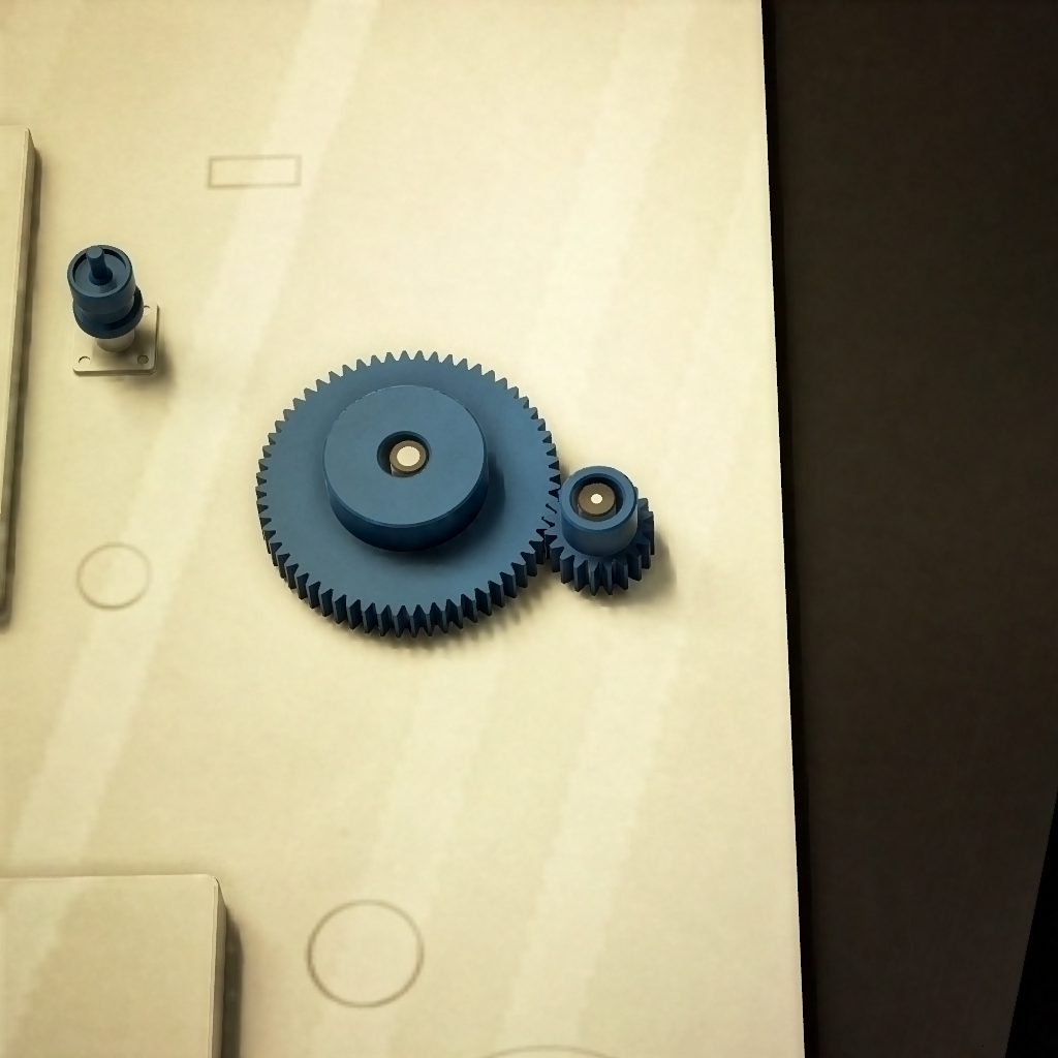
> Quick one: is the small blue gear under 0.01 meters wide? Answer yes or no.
no
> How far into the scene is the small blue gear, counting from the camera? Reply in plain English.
Roughly 0.761 meters.
